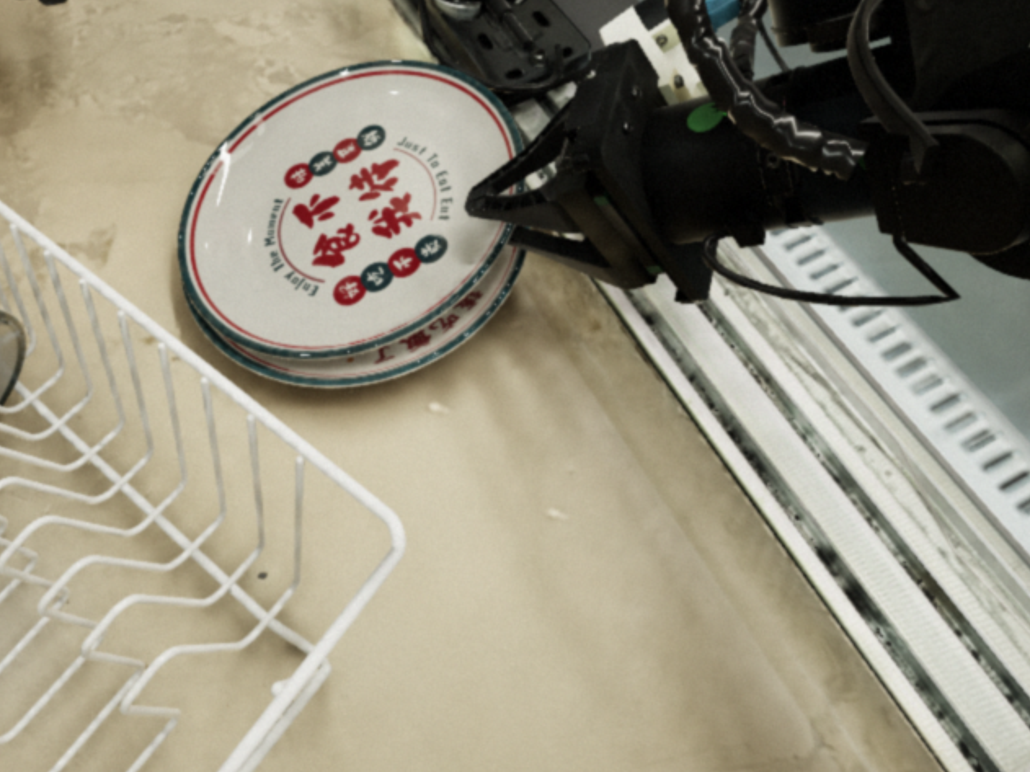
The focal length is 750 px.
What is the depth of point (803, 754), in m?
0.30
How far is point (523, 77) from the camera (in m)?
0.47
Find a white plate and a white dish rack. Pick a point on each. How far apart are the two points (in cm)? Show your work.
White plate: at (395, 149), depth ≈ 44.3 cm
White dish rack: at (255, 745), depth ≈ 22.1 cm
Offset across the image ≈ 22.5 cm
Depth offset = 44.3 − 22.1 = 22.2 cm
Straight-line distance = √(offset across the image² + depth offset²) = √(22.5² + 22.2²) = 31.6 cm
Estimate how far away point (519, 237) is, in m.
0.37
